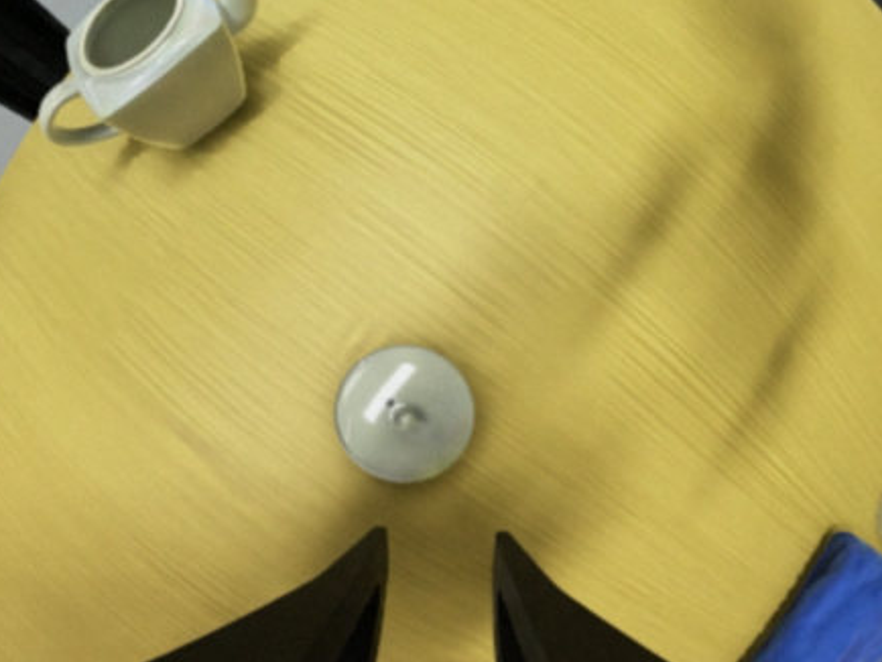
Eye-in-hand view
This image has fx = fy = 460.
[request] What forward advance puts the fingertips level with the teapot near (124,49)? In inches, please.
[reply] Roughly 3.3 in ahead of the tips.
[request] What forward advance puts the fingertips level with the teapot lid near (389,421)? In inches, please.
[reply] Roughly 2.9 in ahead of the tips.
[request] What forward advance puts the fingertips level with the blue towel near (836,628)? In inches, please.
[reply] Roughly 1.3 in ahead of the tips.
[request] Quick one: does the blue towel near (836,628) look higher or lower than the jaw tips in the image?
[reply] The blue towel near (836,628) is lower in the image.
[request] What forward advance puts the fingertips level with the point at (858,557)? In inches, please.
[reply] Roughly 2.1 in ahead of the tips.
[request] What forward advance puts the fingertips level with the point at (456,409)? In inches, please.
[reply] Roughly 3.1 in ahead of the tips.
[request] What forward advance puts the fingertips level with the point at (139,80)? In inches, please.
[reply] Roughly 1.8 in ahead of the tips.
